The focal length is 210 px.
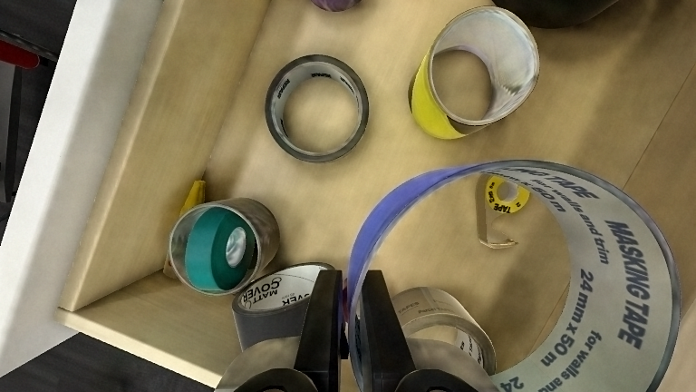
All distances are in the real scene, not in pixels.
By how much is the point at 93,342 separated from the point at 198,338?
1.511 metres

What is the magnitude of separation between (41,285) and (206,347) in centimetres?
11.1

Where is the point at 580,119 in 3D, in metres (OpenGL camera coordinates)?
(0.235, 0.078, -0.216)

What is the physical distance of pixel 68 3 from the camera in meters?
0.887

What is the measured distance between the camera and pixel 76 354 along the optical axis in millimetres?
1033

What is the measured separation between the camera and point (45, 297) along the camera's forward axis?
0.144m

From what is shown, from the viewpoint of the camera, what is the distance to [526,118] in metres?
0.216

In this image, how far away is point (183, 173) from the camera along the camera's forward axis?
0.648 feet

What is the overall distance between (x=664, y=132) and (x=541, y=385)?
127 millimetres

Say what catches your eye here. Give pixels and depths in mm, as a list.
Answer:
- blue tape (624, 271): 62 mm
- small yellow tape dispenser (508, 199): 216 mm
- dark grey tape (295, 74): 196 mm

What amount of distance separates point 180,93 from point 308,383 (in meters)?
0.206

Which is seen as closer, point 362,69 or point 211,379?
point 211,379

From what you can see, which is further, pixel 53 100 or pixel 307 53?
pixel 307 53

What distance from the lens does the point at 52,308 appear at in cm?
15.1

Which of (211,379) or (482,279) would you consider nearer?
(211,379)

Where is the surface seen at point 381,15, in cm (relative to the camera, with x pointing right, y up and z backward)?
(3.3, 17.6, -20.9)

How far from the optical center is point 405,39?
0.690ft

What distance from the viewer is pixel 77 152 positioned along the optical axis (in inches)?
4.98
